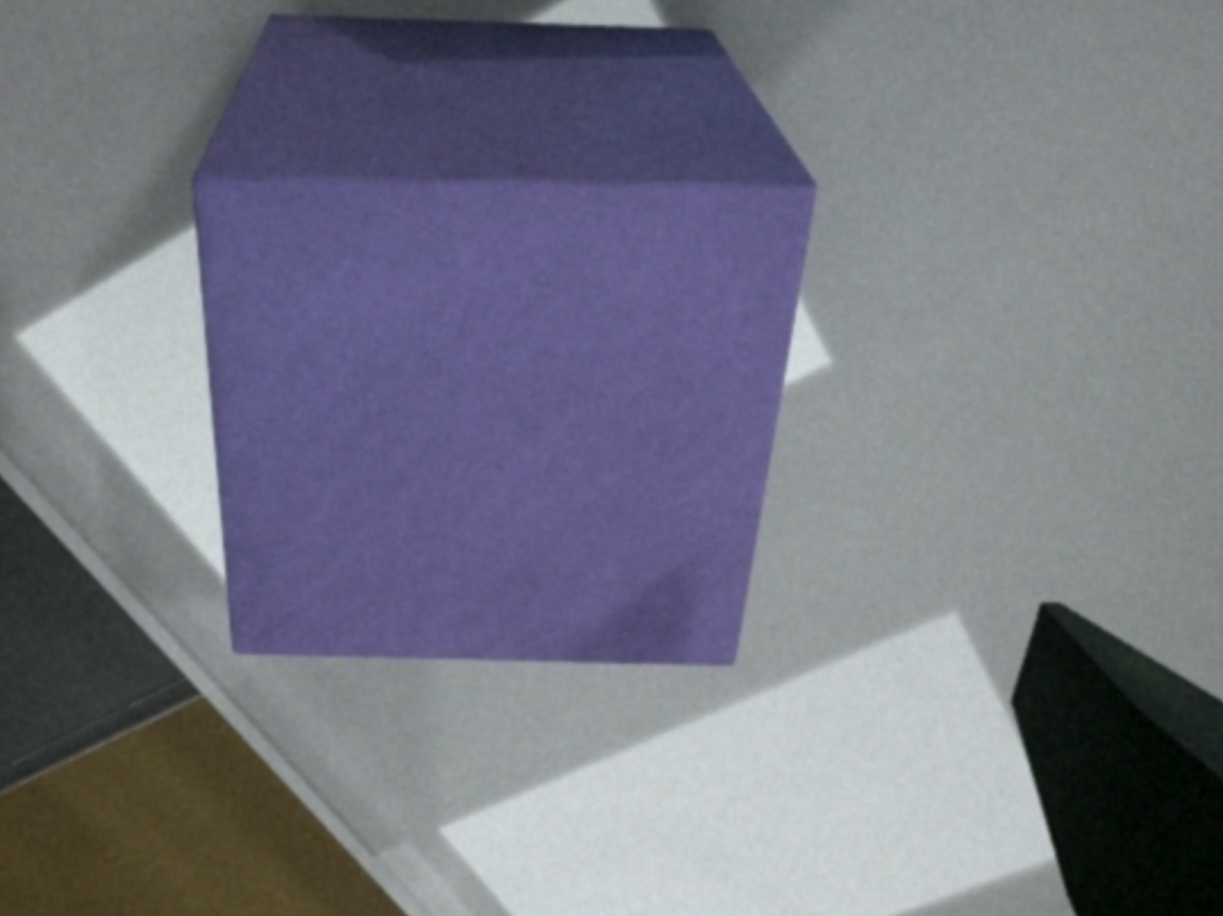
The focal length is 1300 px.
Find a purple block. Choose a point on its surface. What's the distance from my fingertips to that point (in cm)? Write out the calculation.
Where the fingertips would meet: pixel (403, 669), depth ≈ 10.3 cm
Purple block: pixel (478, 219), depth ≈ 12.4 cm
Forward = object depth − fingertip depth = 12.4 − 10.3 = 2.1 cm
Right of the fingertips ≈ 0.6 cm
Down from the fingertips ≈ -4.0 cm
Distance = √(forward² + right² + down²) = √(2.1² + 0.6² + (-4.0)²) = 4.6 cm
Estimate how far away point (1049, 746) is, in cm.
9.8
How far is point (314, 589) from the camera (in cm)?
14.7
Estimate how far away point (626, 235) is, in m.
0.12
